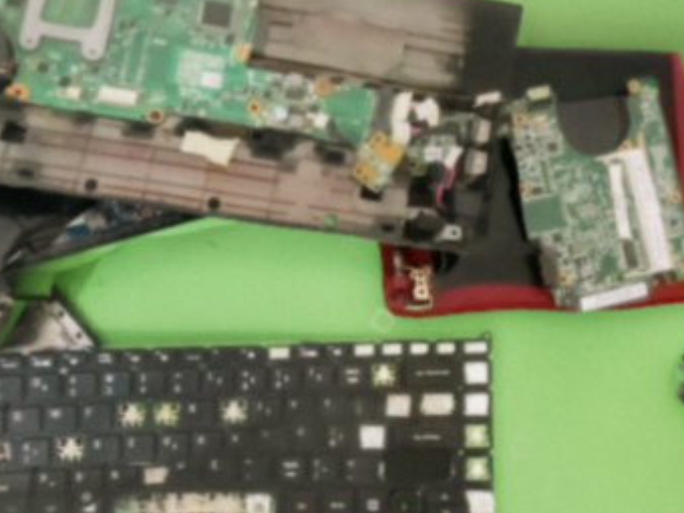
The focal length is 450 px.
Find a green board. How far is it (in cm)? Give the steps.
Pixel: (602, 240)
Opposite edges: (589, 100), (617, 305)
Apparent span = √((617 - 589)² + (305 - 100)²) = 207 px
Actual span ≈ 12.5 cm
Distance = focal length × actual span / apparent span = 450 × 12.5 / 207 = 27.2 cm
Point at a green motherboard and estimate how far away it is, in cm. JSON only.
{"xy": [228, 33], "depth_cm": 24.5}
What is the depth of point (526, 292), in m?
0.272
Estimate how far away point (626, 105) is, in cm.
27.9
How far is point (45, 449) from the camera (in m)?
0.257
